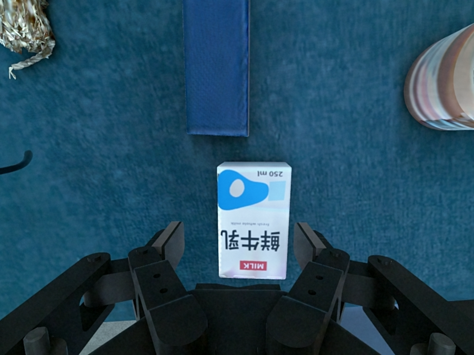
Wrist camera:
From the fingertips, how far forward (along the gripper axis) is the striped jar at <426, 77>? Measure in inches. about 2.2 inches
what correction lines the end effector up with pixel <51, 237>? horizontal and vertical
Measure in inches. left: 8.8 inches; down: 2.1 inches
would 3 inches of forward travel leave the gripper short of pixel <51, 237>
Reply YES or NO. YES
